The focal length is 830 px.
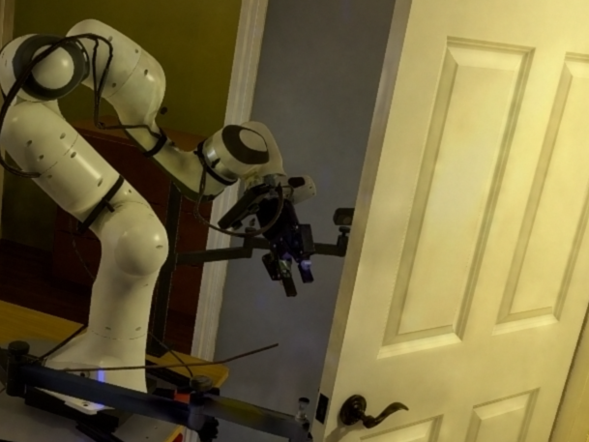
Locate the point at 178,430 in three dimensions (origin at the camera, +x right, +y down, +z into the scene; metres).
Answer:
(-0.227, 0.411, 1.610)

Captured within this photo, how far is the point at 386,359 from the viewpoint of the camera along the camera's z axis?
5.327ft

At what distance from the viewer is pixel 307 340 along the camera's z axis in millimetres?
2389

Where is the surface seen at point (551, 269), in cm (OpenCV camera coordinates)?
(57.9, 10.9, 188.5)

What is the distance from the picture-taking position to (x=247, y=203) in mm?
1520

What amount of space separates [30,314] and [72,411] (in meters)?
0.517

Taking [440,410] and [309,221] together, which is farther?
[309,221]

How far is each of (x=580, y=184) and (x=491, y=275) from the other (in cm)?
30.4

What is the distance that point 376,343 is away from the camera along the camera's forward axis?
5.215 feet

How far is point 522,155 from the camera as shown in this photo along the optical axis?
1.679 metres

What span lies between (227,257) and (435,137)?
0.658 m

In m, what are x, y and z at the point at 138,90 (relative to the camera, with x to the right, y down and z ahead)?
(-0.267, -0.224, 1.423)

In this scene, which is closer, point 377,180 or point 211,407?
point 211,407

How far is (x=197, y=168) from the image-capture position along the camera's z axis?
5.156 feet

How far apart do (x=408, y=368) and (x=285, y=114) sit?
34.00 inches

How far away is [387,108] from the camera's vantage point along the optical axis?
1.413 m

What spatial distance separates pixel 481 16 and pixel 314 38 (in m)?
0.778

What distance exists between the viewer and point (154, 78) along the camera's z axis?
143.5cm

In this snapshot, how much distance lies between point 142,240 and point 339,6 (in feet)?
3.396

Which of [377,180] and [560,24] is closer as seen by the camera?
[377,180]

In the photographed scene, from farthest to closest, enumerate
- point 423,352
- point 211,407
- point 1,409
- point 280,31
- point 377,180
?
point 280,31 > point 423,352 > point 1,409 > point 377,180 > point 211,407

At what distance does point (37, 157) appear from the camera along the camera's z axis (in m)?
1.353

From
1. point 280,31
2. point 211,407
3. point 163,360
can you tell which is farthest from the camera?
point 280,31
